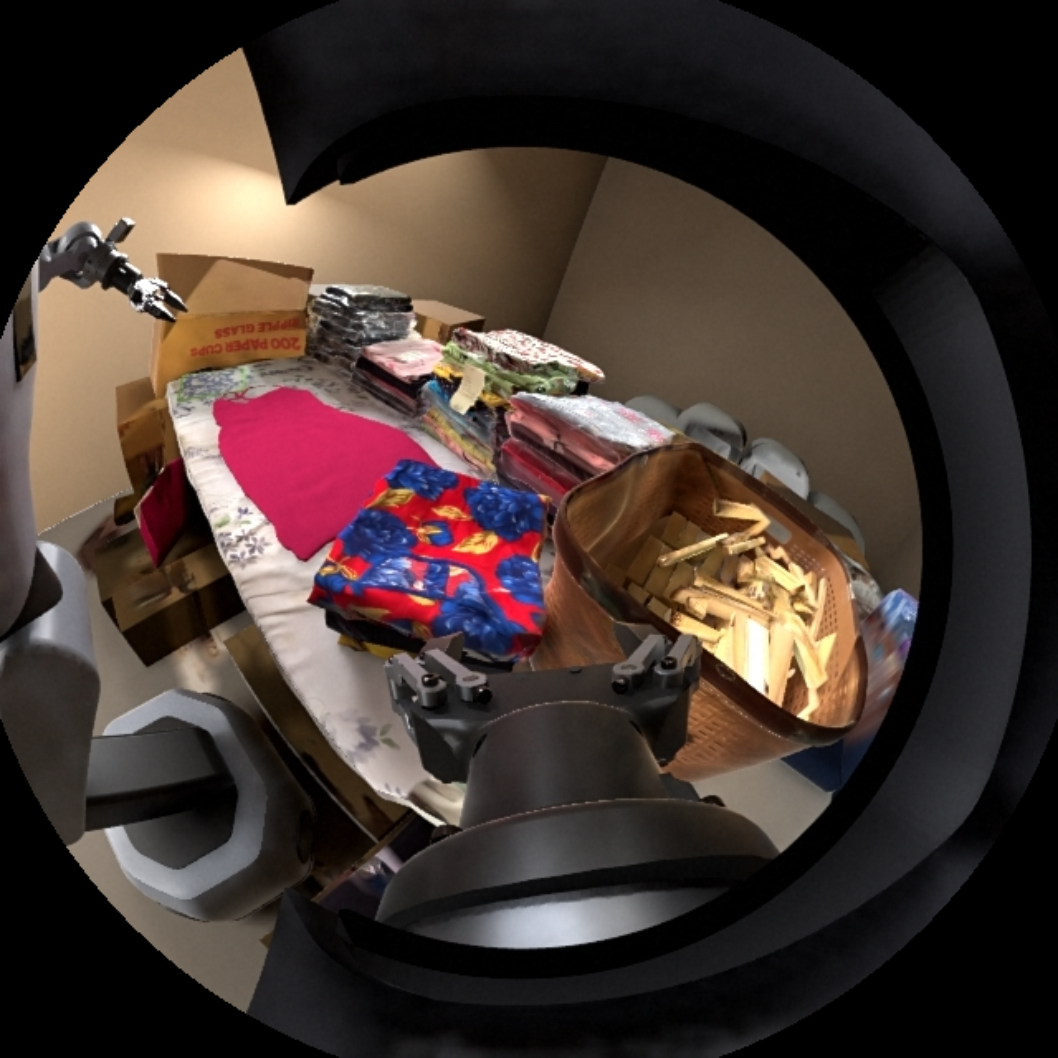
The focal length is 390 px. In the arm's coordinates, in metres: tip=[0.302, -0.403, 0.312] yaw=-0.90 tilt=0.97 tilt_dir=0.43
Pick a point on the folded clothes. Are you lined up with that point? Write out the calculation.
Folded clothes: pixel (582, 473)
Spot straight below the gripper: (468, 751)
Error right in the image ≈ 0.123 m
Error up in the image ≈ 0.362 m
Image right, in the arm's axes = (cos(yaw), sin(yaw)) = (cos(-0.90), sin(-0.90)) = (0.622, -0.783)
Image up, in the arm's axes = (-sin(yaw), cos(yaw)) = (0.783, 0.622)
Move = error right × image right + error up × image up = 0.123 × (0.622, -0.783) + 0.362 × (0.783, 0.622) = (0.360, 0.129) m
Goal = tip + move = (0.302, -0.403) + (0.360, 0.129) = (0.662, -0.274) m
Distance to move = √(0.360² + 0.129²) = 0.382 m
Lined up (within 0.02 m)? 0.382 ≥ 0.02, so no
